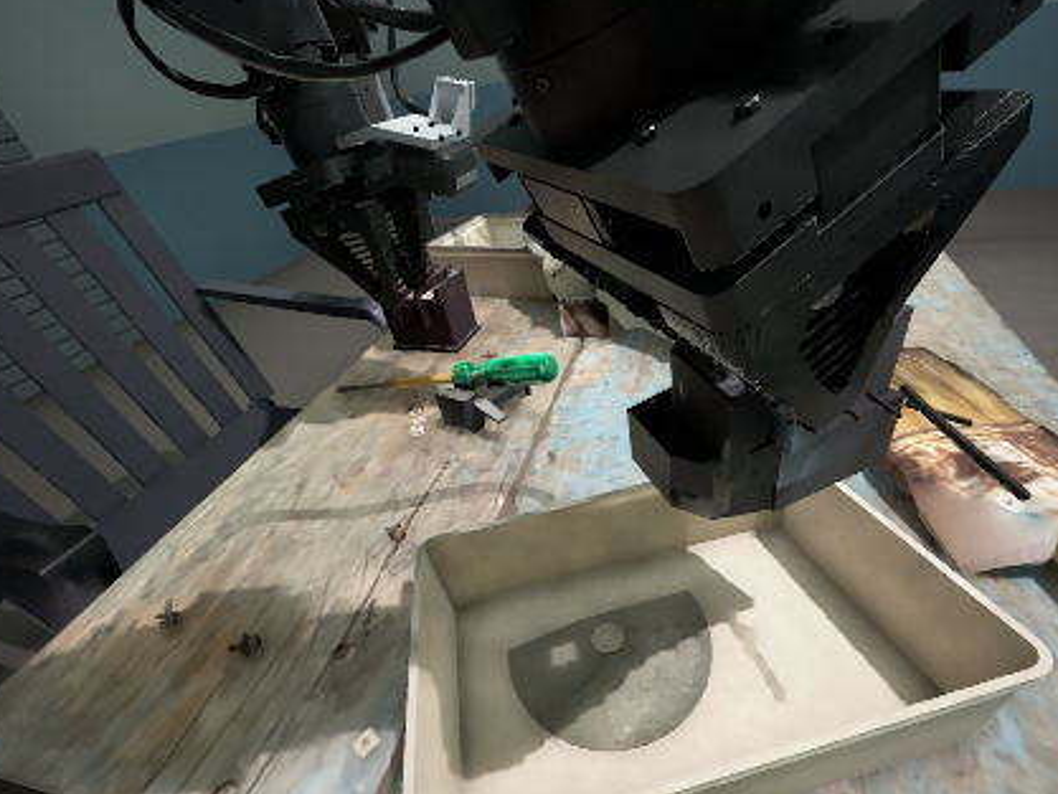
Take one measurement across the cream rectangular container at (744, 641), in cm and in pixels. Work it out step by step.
Real span ≈ 21.6 cm
Edges: (406, 728), (968, 584)
Span in the image = √((968 - 406)² + (728 - 584)²) = 580 px
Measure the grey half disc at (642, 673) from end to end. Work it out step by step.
Real span ≈ 9.0 cm
Edges: (524, 707), (712, 653)
Span in the image = √((712 - 524)² + (707 - 653)²) = 196 px
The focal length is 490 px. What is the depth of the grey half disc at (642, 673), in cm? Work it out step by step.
Distance from the camera = focal length · real span / span in the image = 490 · 9.0 / 196 = 22.5 cm
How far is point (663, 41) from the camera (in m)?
0.07
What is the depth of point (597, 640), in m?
0.24
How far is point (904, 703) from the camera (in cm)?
20.5
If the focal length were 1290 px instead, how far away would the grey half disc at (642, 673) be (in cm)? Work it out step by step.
Distance from the camera = focal length · real span / span in the image = 1290 · 9.0 / 196 = 59.2 cm
